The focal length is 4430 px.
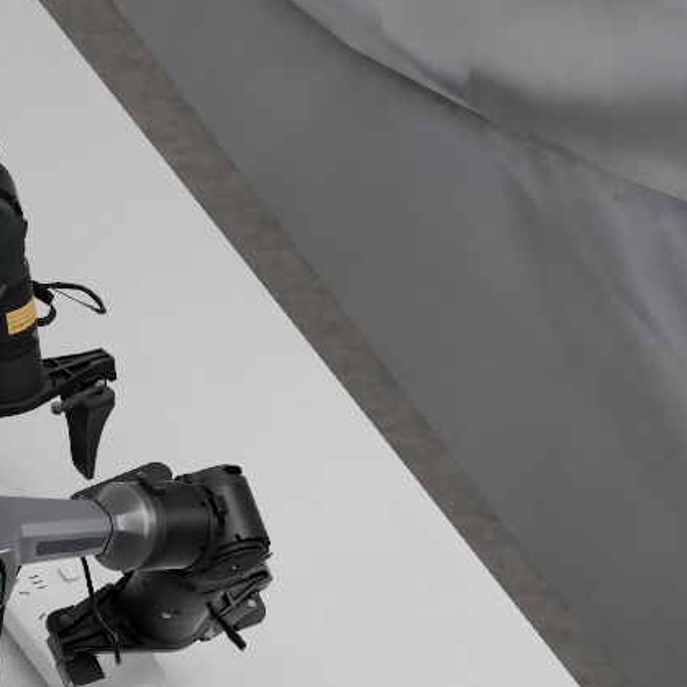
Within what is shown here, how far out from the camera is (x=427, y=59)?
14.471ft

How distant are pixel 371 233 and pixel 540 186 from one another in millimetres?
430

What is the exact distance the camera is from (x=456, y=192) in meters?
4.442

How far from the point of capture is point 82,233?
359.0 centimetres

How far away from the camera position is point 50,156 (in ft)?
12.047

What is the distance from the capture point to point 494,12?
4.218m

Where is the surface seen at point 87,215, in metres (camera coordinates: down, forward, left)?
(-0.104, 3.610, 0.208)

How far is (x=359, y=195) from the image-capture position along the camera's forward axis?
4.667 m

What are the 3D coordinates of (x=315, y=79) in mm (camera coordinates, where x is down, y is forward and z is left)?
(-280, 4710, 30)

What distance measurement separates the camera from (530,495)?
4433 millimetres

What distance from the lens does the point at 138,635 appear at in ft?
9.858

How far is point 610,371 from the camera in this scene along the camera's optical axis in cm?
421.4

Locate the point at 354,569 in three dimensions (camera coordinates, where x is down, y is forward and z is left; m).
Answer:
(0.167, 3.282, -0.009)
